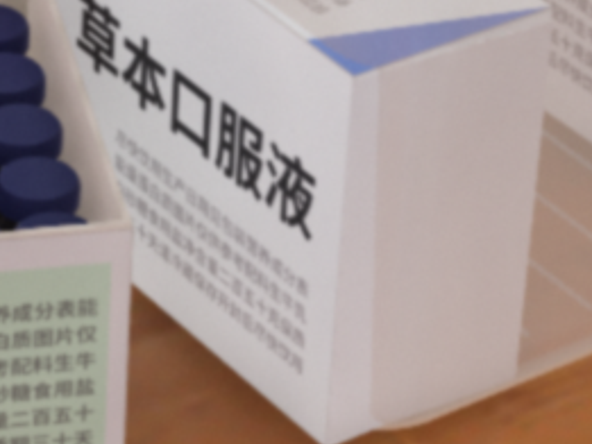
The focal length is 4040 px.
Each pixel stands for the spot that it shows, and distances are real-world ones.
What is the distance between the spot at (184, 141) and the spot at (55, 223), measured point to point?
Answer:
Around 6.1 cm.
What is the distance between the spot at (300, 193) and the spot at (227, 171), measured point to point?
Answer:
Around 2.4 cm.
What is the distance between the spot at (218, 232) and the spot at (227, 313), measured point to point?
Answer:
Around 1.8 cm.
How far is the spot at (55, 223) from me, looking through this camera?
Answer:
Around 73.4 cm.
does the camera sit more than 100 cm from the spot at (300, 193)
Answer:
No.
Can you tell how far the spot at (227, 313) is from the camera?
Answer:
Around 79.5 cm.
